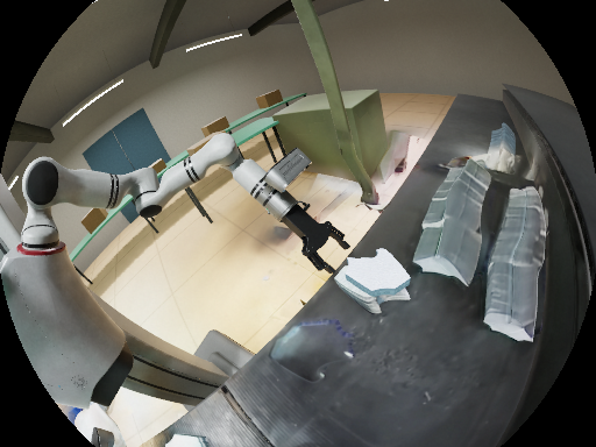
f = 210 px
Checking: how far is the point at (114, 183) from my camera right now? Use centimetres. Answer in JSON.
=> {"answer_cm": 28}
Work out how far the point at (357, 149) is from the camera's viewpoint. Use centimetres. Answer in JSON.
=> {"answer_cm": 171}
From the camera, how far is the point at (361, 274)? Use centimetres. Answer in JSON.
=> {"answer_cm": 41}
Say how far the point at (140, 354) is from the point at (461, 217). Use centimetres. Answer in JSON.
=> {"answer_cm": 92}
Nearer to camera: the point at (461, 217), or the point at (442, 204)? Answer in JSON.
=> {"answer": "point at (461, 217)"}
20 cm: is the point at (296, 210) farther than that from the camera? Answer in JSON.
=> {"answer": true}
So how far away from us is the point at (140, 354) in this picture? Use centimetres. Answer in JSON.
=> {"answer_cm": 39}
